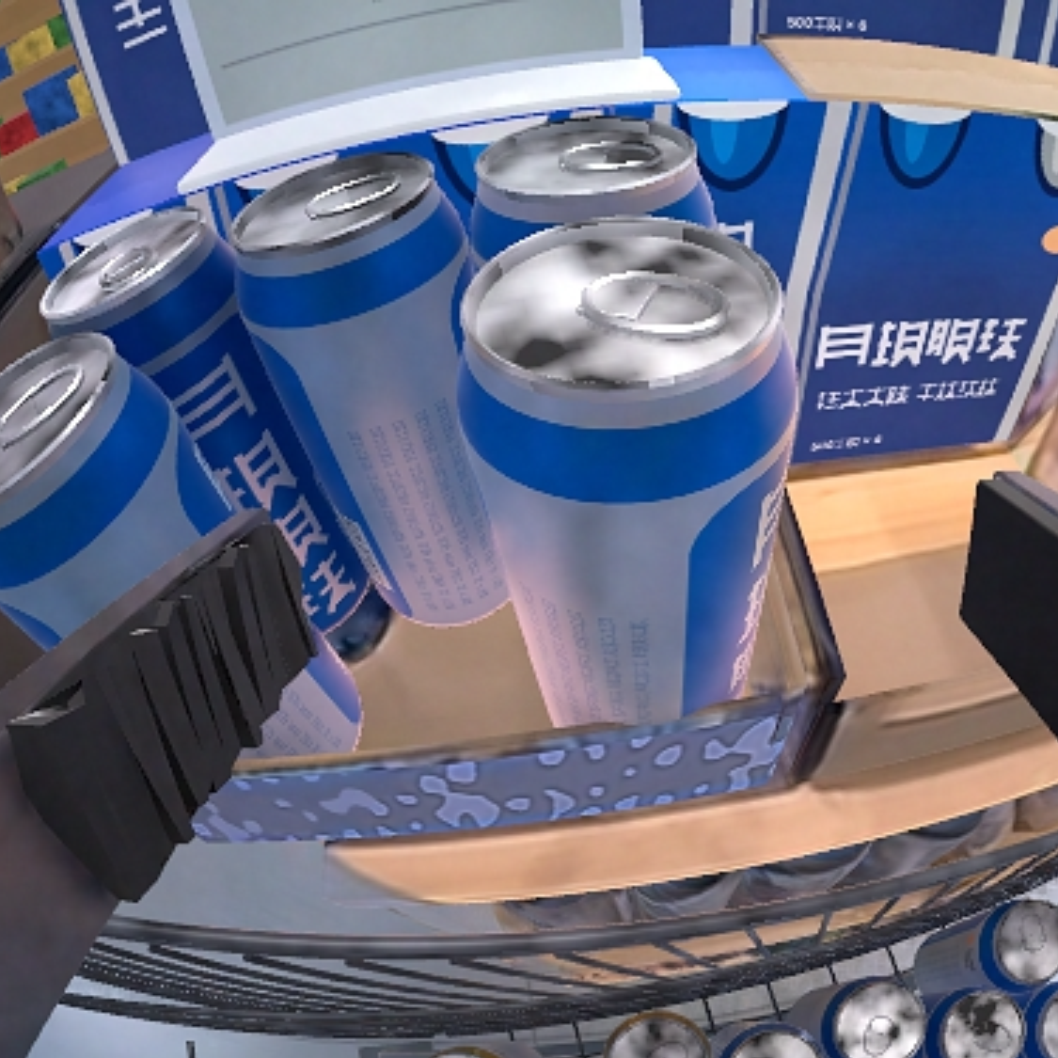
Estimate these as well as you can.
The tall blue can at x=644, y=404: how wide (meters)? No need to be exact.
Approx. 0.06 meters.

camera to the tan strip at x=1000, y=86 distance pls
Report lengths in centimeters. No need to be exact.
Approx. 20 centimeters.

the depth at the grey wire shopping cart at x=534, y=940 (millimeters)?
Approx. 188 millimeters.

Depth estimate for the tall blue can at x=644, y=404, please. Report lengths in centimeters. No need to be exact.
Approx. 10 centimeters.

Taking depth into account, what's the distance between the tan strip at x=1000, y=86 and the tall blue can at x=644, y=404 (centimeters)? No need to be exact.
Approx. 22 centimeters.

